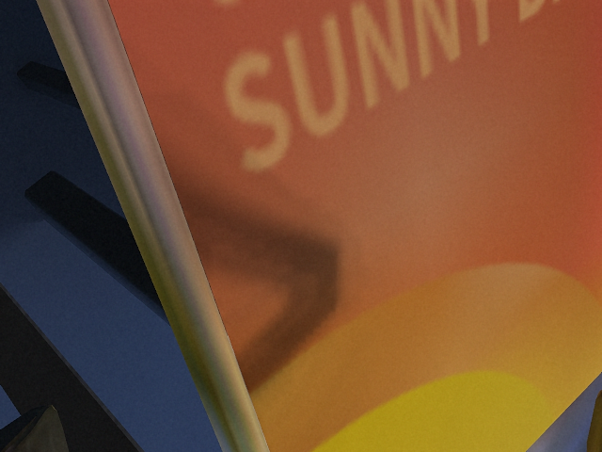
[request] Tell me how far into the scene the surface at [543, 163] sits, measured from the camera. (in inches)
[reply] 6.3 in from the camera.
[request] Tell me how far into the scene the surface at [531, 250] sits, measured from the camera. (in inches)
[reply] 6.7 in from the camera.
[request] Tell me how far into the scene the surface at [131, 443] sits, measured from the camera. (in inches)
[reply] 16.0 in from the camera.
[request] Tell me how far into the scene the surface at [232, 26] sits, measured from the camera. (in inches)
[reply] 3.8 in from the camera.
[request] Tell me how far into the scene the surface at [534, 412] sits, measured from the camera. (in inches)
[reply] 8.0 in from the camera.
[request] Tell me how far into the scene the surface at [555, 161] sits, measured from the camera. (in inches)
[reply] 6.5 in from the camera.
